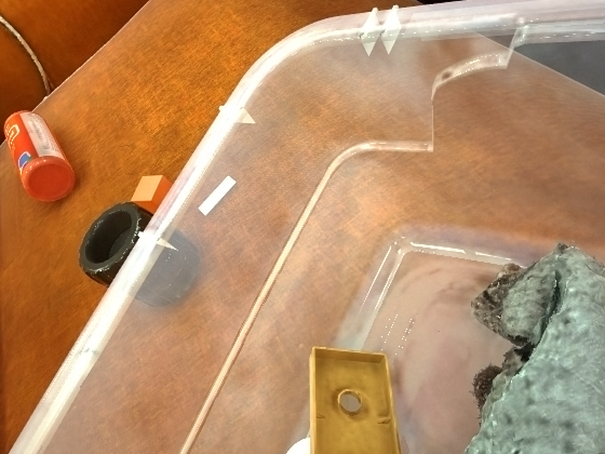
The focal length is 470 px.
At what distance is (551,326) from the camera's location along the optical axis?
17.8cm

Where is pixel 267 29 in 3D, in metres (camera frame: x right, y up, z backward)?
(-0.038, 0.205, -0.485)

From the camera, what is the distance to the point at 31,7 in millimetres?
631

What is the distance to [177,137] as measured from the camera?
459 millimetres

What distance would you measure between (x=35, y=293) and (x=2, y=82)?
0.387 metres

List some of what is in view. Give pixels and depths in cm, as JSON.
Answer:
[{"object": "orange bottle", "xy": [37, 173], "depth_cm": 47.0}]

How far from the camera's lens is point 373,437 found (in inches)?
8.68

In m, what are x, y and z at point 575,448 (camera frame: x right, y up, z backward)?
(0.088, -0.072, -0.157)

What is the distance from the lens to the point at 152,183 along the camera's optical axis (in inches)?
15.52

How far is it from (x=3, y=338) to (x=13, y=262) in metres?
0.089

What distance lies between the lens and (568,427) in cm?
15.9

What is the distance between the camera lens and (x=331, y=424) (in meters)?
0.222

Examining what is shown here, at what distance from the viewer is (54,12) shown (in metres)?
0.643
